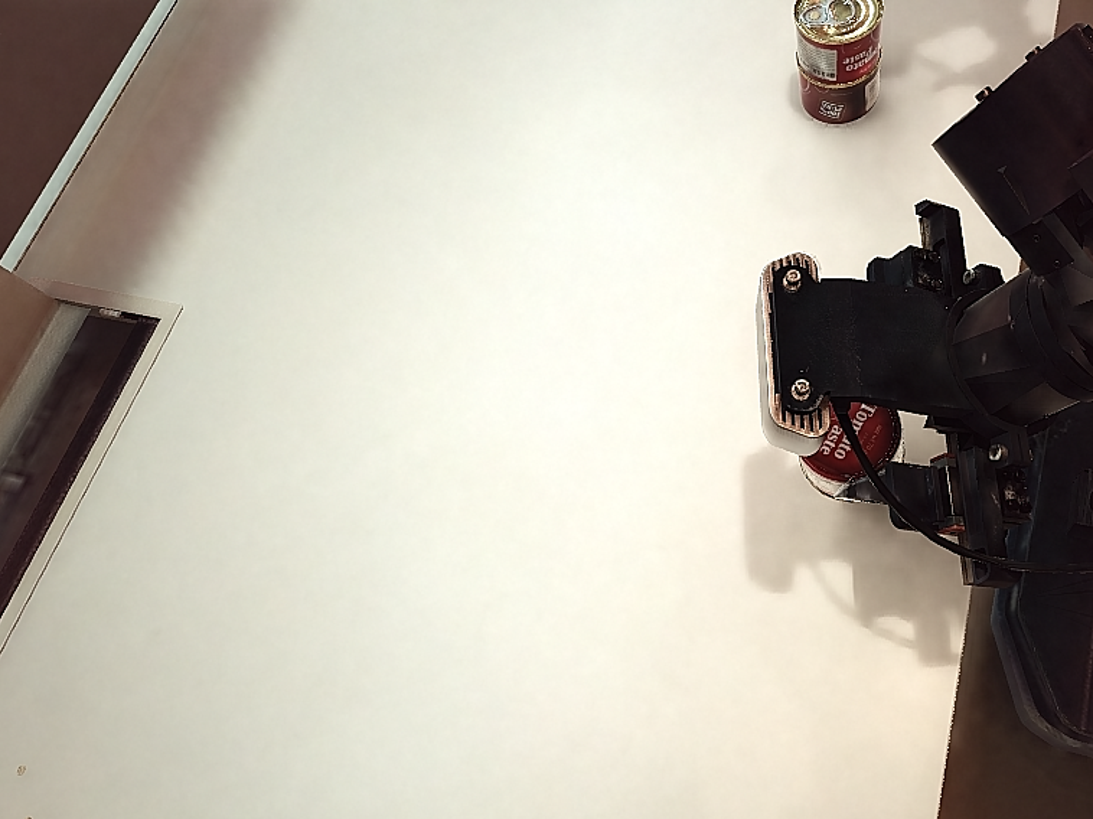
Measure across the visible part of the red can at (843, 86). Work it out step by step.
Actual size: about 5.1 cm
Edges: (800, 89), (879, 84)
Apparent size = sqrt((879 - 800)^2 + (89 - 84)^2) = 79 px
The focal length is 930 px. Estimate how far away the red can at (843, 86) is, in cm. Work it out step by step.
Distance from the camera = focal length * actual size / apparent size = 930 * 5.1 / 79 = 60.0 cm
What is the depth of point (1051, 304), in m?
0.33
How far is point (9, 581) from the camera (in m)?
0.59
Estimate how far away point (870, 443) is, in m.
0.45
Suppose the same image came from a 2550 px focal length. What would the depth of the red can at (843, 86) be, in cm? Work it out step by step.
Distance from the camera = focal length * actual size / apparent size = 2550 * 5.1 / 79 = 164.6 cm
